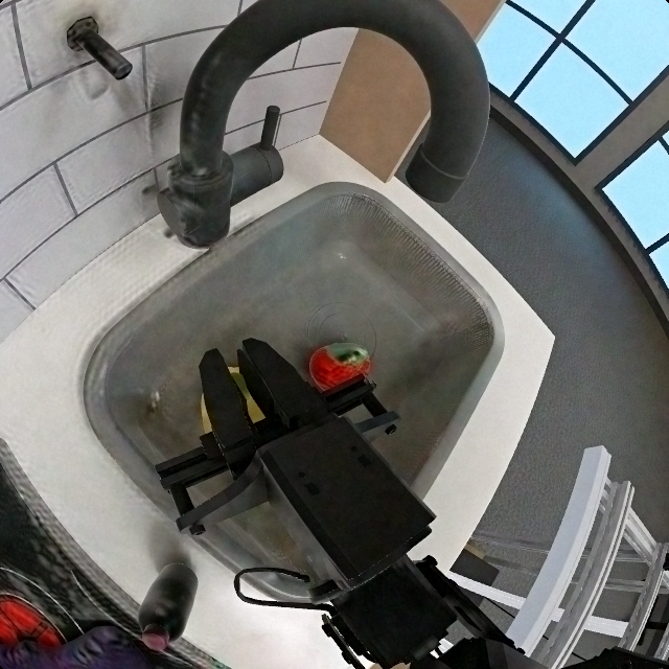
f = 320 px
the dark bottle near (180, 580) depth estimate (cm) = 9.3
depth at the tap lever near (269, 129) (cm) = 14.9
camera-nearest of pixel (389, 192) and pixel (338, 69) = pixel (338, 69)
